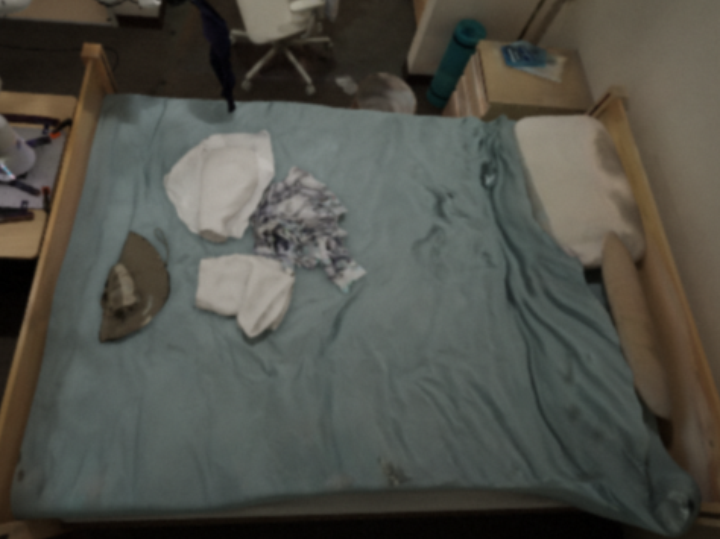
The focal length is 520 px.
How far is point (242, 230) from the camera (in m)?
1.85
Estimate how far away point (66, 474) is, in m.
1.46
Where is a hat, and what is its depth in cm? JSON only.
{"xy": [128, 292], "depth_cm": 166.7}
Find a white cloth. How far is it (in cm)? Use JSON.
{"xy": [221, 181], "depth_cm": 186.5}
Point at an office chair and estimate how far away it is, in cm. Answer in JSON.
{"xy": [272, 11], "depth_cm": 288.1}
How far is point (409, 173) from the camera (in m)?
2.08
